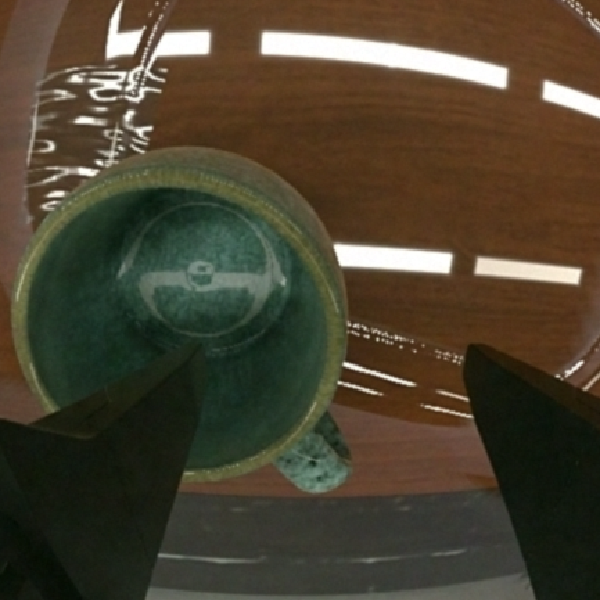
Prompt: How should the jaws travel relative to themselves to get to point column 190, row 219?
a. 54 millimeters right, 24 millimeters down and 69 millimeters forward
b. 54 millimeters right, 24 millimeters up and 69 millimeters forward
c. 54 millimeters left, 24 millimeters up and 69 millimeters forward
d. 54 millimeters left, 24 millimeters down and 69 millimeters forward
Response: c. 54 millimeters left, 24 millimeters up and 69 millimeters forward

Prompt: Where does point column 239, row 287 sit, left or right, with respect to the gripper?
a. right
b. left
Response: b. left

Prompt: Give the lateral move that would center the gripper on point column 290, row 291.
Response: 14 millimeters left

